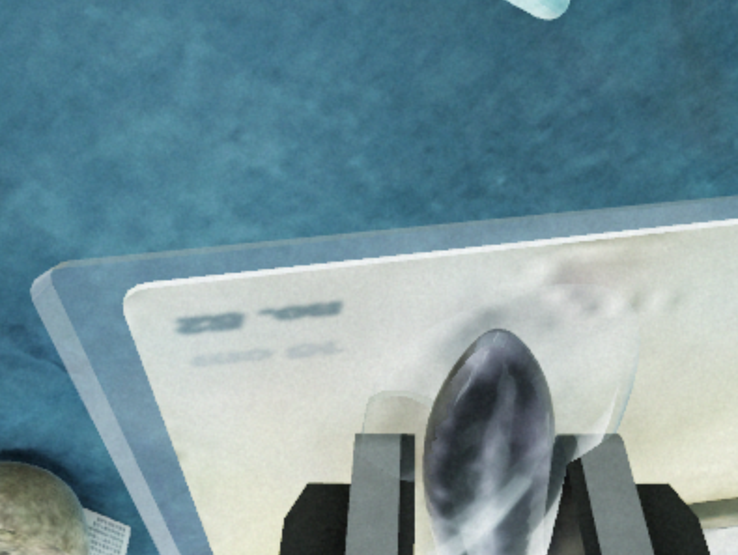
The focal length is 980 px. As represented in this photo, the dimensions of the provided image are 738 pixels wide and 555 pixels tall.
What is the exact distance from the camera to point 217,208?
1.381 feet

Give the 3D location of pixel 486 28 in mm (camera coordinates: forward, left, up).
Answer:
(352, -42, 89)

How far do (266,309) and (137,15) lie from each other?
283mm

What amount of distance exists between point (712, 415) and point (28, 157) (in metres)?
0.343

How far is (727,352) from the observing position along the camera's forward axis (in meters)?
0.108

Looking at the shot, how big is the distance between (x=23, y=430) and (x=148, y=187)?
21.1 cm

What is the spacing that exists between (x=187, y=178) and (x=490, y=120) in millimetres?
127

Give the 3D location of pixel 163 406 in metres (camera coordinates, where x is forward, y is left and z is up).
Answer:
(0.106, 0.022, -0.014)

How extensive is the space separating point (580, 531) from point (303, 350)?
0.108 ft

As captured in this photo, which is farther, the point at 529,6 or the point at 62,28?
the point at 62,28

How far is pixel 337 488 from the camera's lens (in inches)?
4.11

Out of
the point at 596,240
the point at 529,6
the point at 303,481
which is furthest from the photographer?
the point at 529,6

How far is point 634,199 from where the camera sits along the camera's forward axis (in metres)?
0.412

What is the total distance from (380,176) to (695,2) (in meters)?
0.138

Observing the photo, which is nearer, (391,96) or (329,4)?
(329,4)

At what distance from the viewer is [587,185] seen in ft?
1.335

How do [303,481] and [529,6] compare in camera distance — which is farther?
[529,6]

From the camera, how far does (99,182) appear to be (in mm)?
411

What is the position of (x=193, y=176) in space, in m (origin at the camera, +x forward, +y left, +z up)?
(0.408, 0.072, 0.042)

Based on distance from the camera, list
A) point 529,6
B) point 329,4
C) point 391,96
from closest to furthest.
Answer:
point 529,6 < point 329,4 < point 391,96

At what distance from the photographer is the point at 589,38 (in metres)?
0.354

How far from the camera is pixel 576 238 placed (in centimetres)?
9.3

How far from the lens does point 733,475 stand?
0.129 m
